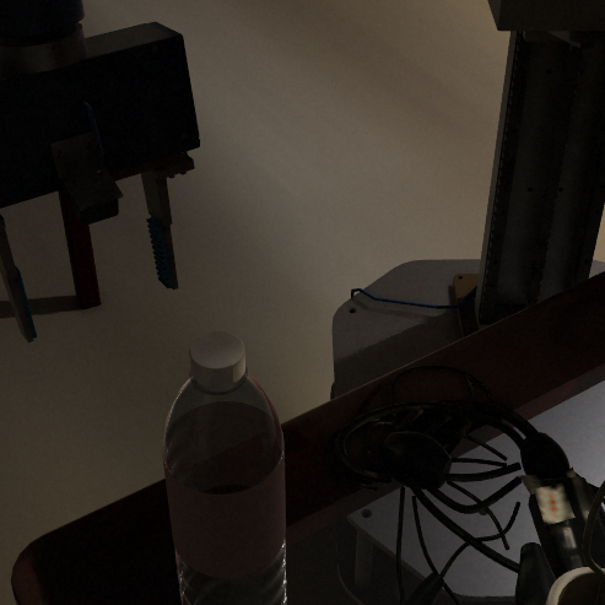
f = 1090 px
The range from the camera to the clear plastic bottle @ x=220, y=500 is 0.617m.
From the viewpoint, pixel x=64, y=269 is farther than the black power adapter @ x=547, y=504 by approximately 1.487m.
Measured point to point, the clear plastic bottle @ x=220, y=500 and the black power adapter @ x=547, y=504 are 0.280m apart.
